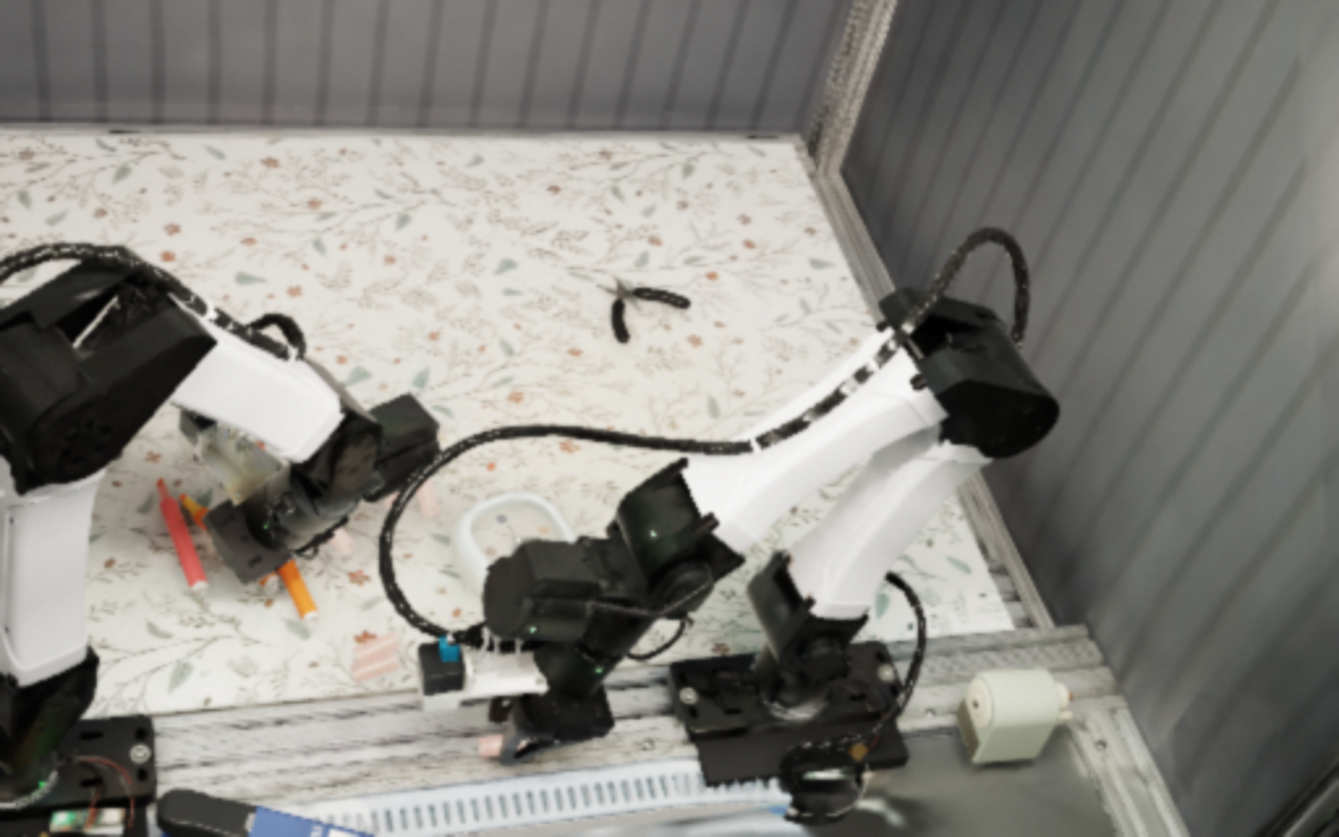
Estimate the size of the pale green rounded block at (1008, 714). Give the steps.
True span ≈ 9.3 cm
Edges: (957, 719), (1064, 710)
Span in the image = sqrt((1064 - 957)^2 + (719 - 710)^2) = 107 px
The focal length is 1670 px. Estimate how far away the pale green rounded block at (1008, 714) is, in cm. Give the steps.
Distance from the camera = focal length * true span / span in the image = 1670 * 9.3 / 107 = 145.1 cm
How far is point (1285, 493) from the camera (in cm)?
125.8
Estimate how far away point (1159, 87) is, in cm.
138.5
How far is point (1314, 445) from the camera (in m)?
1.227
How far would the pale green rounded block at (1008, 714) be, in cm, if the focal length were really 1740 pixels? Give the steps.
Distance from the camera = focal length * true span / span in the image = 1740 * 9.3 / 107 = 151.2 cm
